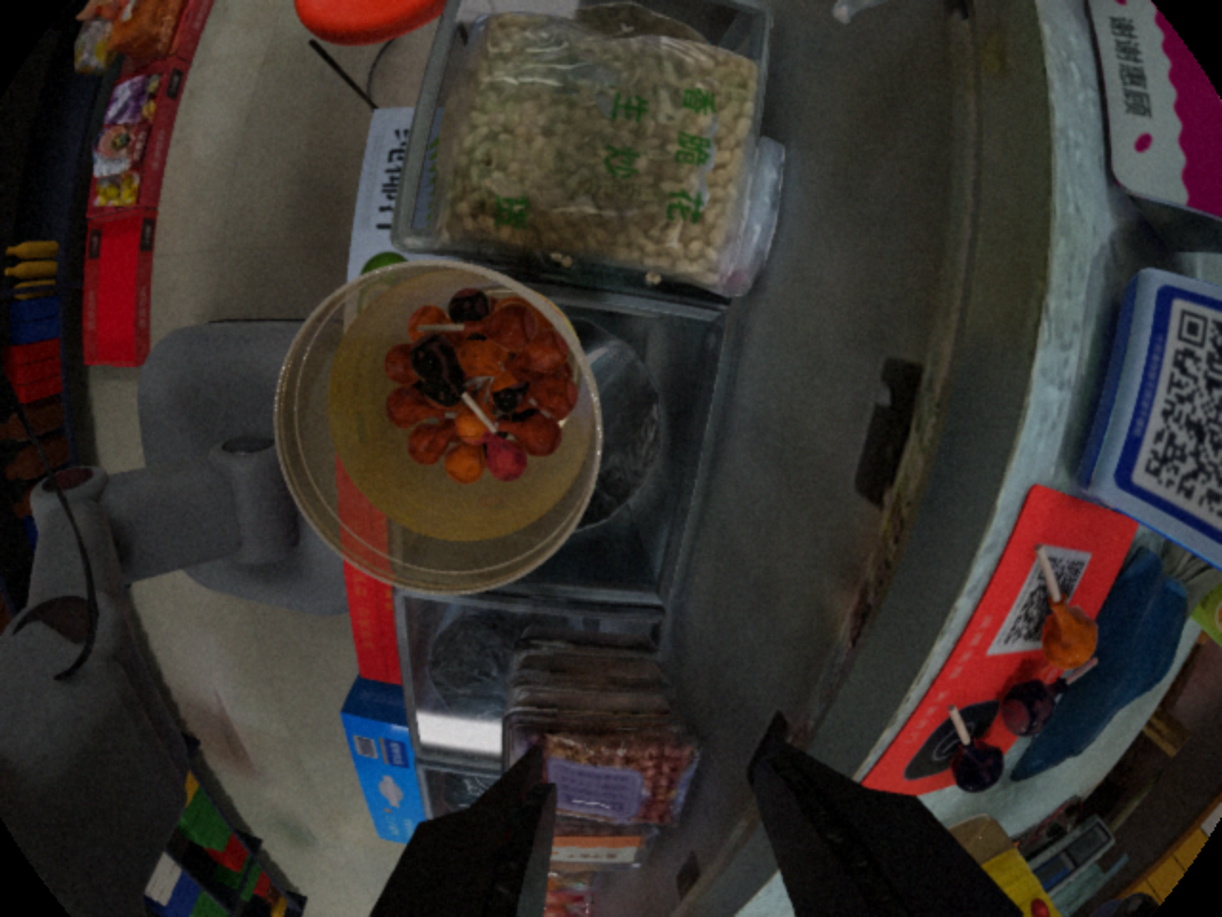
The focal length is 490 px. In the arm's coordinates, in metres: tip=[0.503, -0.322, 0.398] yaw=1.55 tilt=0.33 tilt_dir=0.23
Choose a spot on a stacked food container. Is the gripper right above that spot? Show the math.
Stacked food container: at (585, 681)
Where the gripper would land: (586, 397)
Offset right in the image: about -0.008 m
Offset up in the image: about -0.231 m
Image right, in the arm's axes = (cos(yaw), sin(yaw)) = (cos(1.55), sin(1.55)) = (0.021, 1.000)
Image up, in the arm's axes = (-sin(yaw), cos(yaw)) = (-1.000, 0.021)
Move = offset right * image right + offset up * image up = -0.008 * (0.021, 1.000) + (-0.231) * (-1.000, 0.021) = (0.231, -0.013) m
New position = tip + move = (0.503, -0.322) + (0.231, -0.013) = (0.734, -0.335) m
Distance to move = sqrt(0.231^2 + (-0.013)^2) = 0.231 m
Lined up (within 0.02 m)? 0.231 >= 0.02, so no
